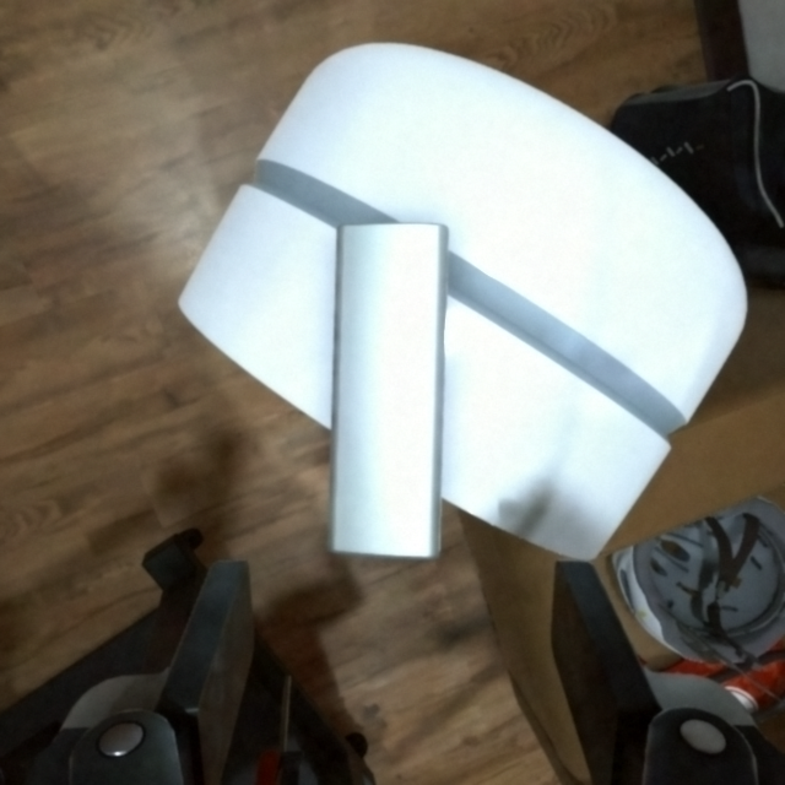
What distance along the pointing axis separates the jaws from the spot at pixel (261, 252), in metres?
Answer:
0.102 metres
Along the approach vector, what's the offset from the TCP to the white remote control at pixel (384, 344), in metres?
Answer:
0.064 metres
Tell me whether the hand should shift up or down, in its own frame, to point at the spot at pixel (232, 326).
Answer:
up
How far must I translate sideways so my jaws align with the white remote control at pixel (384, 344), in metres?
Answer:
left by 0.005 metres
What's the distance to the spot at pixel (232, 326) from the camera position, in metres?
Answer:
0.209 metres
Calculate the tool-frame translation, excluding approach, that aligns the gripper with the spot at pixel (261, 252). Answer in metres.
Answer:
left by 0.044 metres, then up by 0.054 metres
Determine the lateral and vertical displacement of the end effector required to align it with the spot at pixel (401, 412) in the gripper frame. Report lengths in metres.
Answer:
left by 0.000 metres, then up by 0.016 metres
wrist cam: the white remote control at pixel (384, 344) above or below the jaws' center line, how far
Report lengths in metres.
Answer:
up by 0.034 metres
